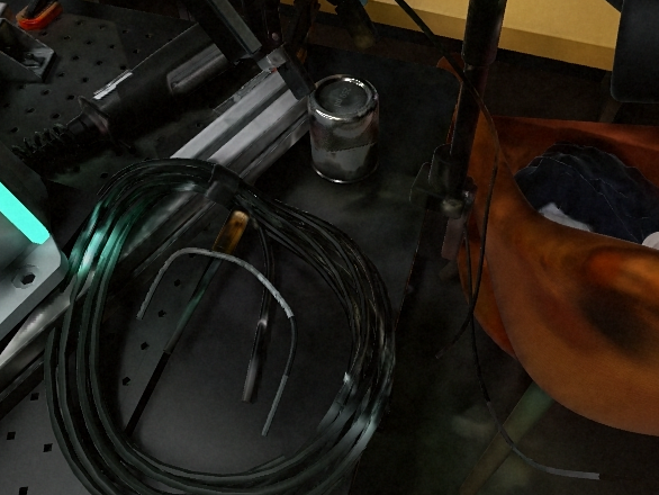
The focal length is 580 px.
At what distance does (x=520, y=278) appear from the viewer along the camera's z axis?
571 millimetres

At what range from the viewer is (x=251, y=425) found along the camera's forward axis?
362 millimetres

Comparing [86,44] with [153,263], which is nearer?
[153,263]

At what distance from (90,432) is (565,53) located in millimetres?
559

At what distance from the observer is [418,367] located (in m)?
1.162

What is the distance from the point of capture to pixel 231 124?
17.30 inches

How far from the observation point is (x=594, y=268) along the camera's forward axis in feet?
1.410

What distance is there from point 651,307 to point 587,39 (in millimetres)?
319

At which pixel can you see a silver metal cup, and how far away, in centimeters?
[348, 135], 42.8 centimeters

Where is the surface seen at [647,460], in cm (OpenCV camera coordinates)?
(58.0, 38.9, 105.7)

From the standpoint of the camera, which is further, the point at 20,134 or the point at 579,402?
the point at 579,402

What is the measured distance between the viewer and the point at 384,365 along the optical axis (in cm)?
36.8

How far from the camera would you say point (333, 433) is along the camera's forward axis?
13.49 inches

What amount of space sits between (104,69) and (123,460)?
36.5 cm

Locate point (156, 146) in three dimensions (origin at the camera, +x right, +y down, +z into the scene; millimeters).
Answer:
(-144, -84, 482)

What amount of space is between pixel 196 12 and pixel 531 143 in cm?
69.2

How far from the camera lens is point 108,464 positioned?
329 millimetres

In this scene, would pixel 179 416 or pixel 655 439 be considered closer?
pixel 179 416
